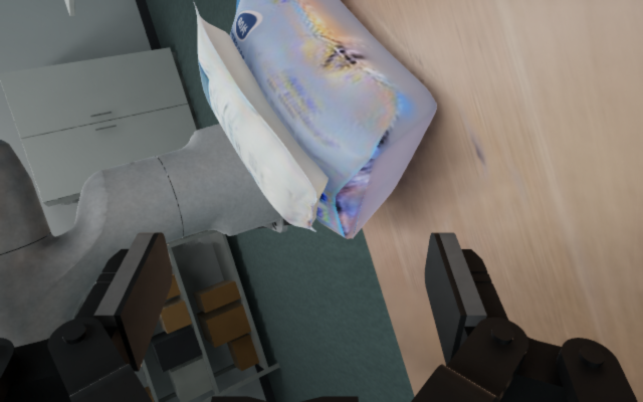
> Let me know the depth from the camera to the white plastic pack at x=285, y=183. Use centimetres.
33.2 cm
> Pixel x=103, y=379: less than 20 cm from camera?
Yes
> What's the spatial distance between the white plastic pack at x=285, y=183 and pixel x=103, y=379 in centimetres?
24.1 cm
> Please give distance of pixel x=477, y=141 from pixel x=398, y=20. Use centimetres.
11.4 cm
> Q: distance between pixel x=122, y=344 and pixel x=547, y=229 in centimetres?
26.8 cm
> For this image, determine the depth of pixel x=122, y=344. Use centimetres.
12.3 cm
